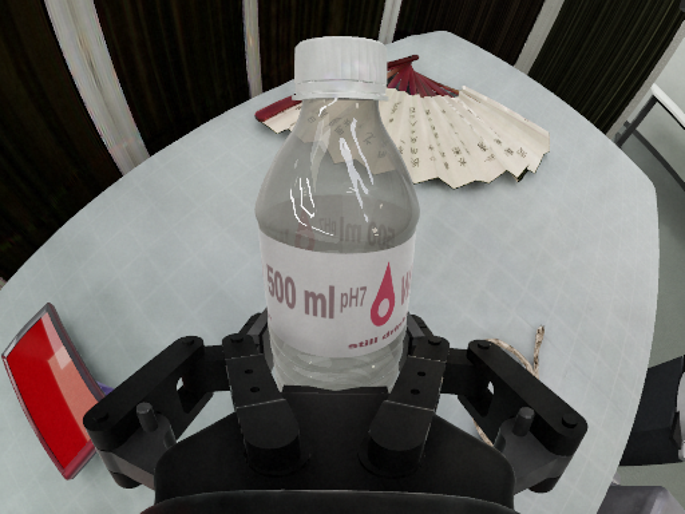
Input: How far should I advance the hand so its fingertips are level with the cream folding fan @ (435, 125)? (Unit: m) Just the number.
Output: 0.303
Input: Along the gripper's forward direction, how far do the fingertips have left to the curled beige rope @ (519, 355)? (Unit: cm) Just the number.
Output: 9.7
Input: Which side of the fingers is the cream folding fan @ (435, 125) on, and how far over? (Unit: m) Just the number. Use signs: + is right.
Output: 0.141
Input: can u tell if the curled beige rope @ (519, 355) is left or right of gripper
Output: right
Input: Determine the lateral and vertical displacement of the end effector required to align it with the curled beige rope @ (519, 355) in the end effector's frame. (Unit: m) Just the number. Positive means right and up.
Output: [0.181, -0.089]
